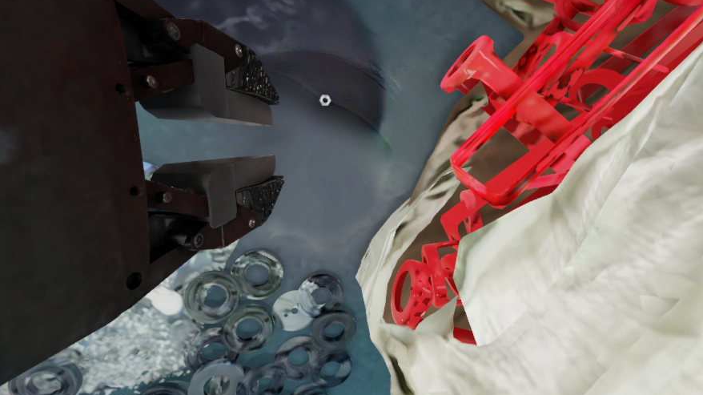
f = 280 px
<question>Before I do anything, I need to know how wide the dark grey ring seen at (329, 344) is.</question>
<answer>1.9 in</answer>
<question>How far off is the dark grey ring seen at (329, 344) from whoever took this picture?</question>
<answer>11.6 in</answer>
